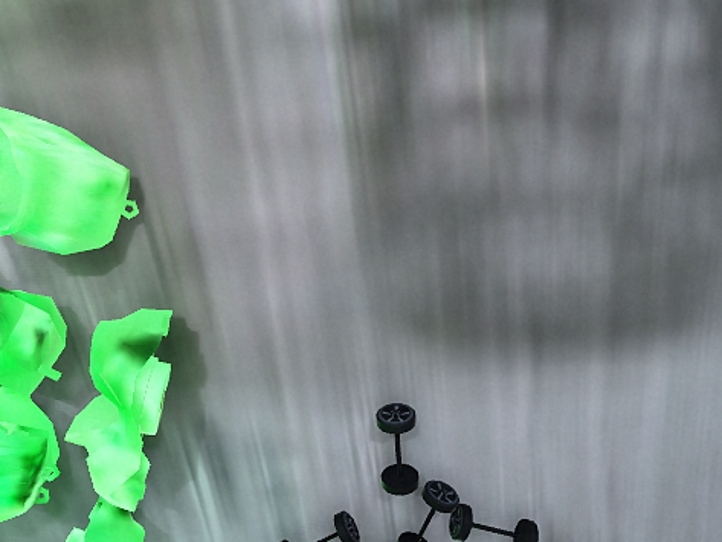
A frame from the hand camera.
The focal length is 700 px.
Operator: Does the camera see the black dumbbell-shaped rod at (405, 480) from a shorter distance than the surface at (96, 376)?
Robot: Nope.
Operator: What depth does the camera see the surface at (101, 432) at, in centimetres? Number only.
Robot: 18.8
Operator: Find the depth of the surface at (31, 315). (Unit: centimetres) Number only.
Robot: 20.0
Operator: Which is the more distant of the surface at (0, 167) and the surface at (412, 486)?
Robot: surface at (412, 486)
